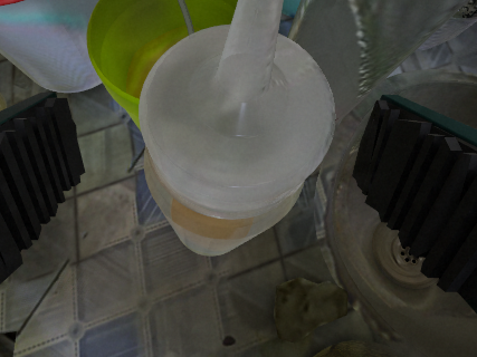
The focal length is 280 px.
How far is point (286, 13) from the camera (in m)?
0.36
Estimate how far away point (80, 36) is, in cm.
25.9
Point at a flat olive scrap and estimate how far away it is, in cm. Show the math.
Position in the image: (309, 304)
Edges: (273, 309), (347, 313)
Apparent size = √((347 − 273)² + (313 − 309)²) = 74 px
True size ≈ 6.8 cm
Depth = focal length × true size ÷ apparent size = 280 × 6.8 ÷ 74 = 25.7 cm
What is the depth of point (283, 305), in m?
0.26
